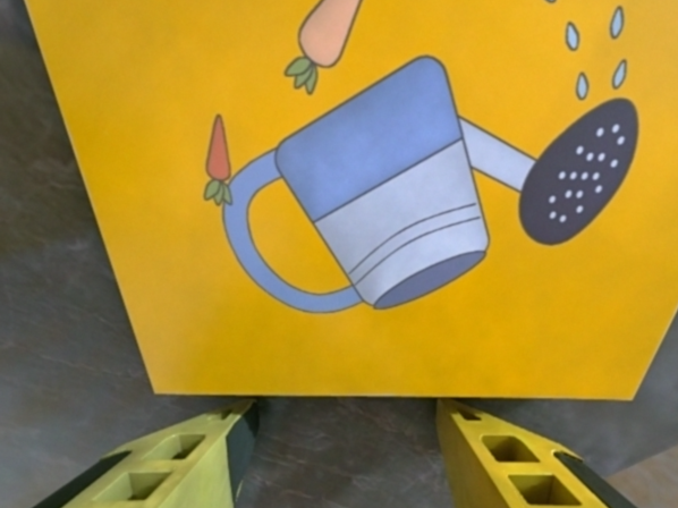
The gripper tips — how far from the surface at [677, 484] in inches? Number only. 7.9
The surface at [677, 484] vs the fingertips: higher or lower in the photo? lower
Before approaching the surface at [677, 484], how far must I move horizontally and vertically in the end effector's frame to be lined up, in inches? 7.1 right; 3.2 down
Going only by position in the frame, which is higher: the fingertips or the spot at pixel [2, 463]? the fingertips
